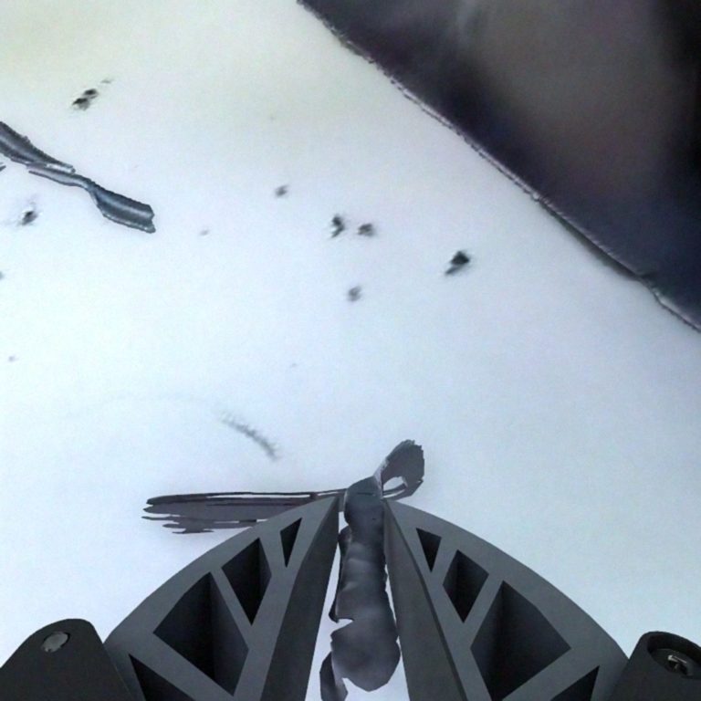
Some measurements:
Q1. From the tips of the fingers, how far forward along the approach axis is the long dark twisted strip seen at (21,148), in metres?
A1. 0.202 m

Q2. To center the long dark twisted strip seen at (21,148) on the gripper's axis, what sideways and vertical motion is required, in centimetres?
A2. 20.5 cm to the left, 13.2 cm up

